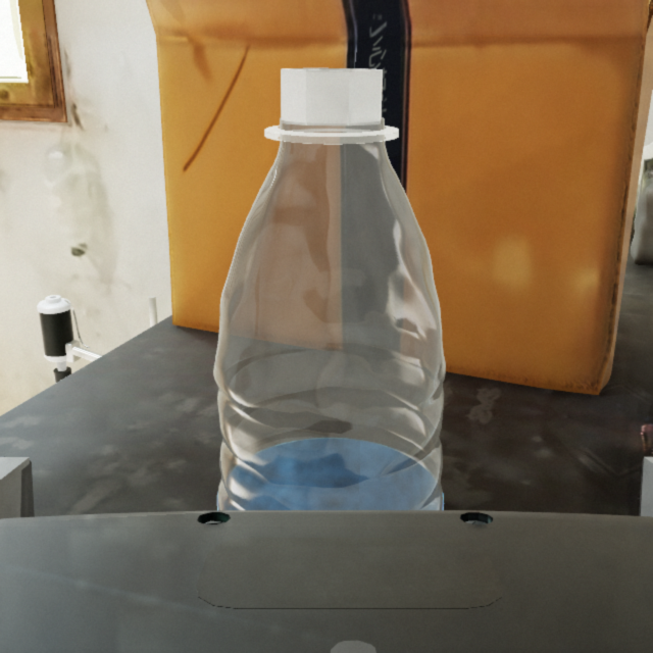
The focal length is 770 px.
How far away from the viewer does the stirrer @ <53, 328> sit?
50.1 inches
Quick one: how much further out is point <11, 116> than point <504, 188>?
33.4 inches
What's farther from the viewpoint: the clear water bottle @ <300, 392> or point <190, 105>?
point <190, 105>
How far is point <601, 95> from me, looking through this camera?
18.0 inches
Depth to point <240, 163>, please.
22.8 inches
